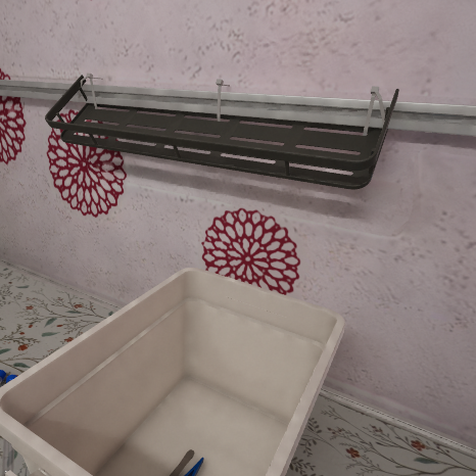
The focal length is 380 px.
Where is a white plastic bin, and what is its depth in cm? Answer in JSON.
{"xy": [205, 340], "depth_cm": 55.9}
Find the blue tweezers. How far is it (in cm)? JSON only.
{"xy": [194, 470], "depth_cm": 43.3}
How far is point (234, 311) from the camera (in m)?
0.528
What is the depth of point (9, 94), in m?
0.736
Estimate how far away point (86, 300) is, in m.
0.778
